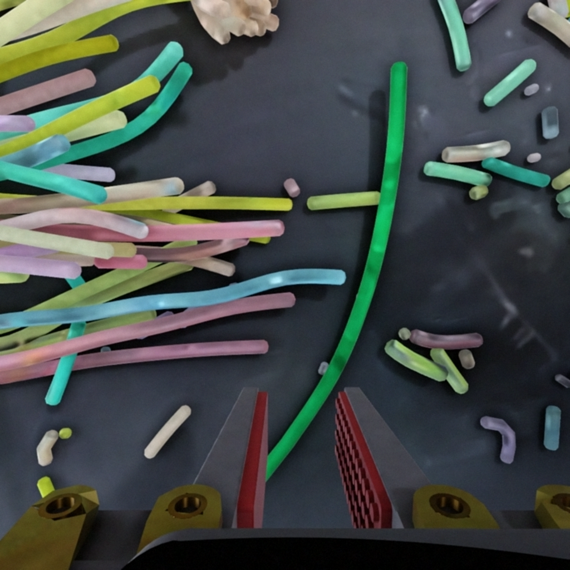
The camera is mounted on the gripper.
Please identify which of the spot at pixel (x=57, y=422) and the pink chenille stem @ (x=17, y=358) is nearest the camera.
The nearer one is the pink chenille stem @ (x=17, y=358).
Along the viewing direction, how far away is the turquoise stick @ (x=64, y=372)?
Around 18.2 cm.
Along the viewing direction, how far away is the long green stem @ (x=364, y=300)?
18.5 cm from the camera.
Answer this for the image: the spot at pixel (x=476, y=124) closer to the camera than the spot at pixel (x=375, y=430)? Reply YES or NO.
NO
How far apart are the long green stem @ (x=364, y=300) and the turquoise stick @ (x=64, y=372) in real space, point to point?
Close to 14.2 cm.
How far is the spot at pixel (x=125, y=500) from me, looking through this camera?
The depth is 20.7 cm.
